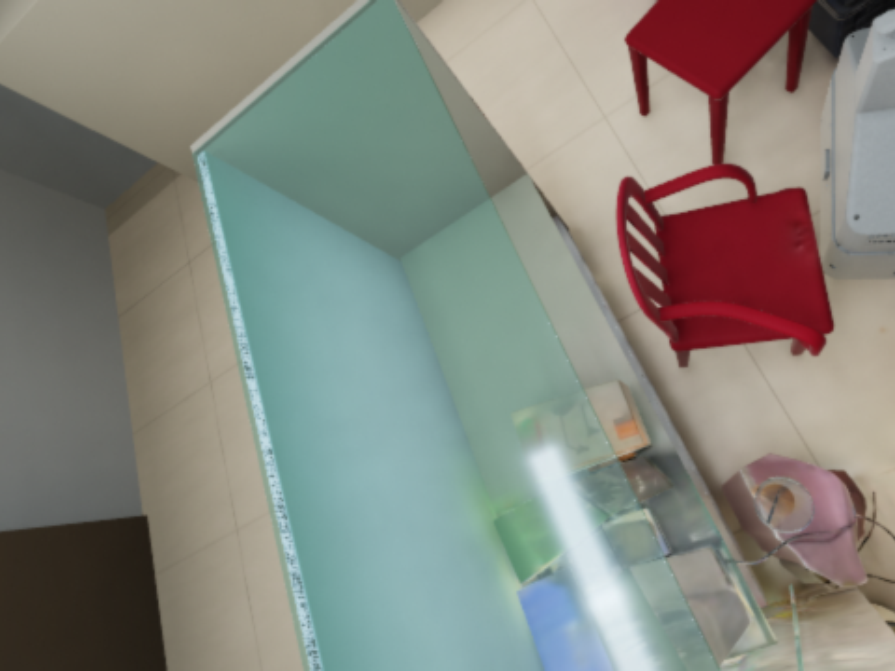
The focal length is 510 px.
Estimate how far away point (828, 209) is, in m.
1.221
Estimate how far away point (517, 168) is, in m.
1.323
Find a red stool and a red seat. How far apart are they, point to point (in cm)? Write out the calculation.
Red stool: at (739, 30), depth ≈ 125.6 cm
Red seat: at (729, 245), depth ≈ 116.7 cm
Offset across the image ≈ 54.7 cm
Depth offset = 125.6 − 116.7 = 8.9 cm
Total distance = √(offset across the image² + depth offset²) = √(54.7² + 8.9²) = 55.4 cm
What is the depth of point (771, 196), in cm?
115.3
